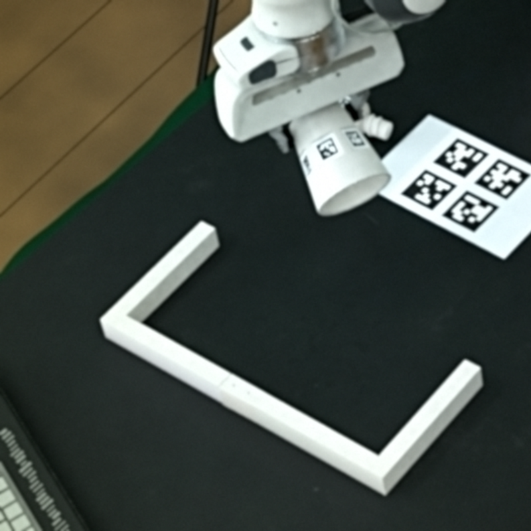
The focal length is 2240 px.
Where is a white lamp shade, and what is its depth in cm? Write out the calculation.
Location: (360, 178)
Endpoints: (304, 171), (369, 144)
Apparent span = sqrt((369 - 304)^2 + (171 - 144)^2) = 70 px
Actual span ≈ 7.4 cm
Distance from the camera = focal length * actual span / apparent span = 2240 * 7.4 / 70 = 236.8 cm
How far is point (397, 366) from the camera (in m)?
2.38
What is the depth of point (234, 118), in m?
2.30
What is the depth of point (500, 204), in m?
2.52
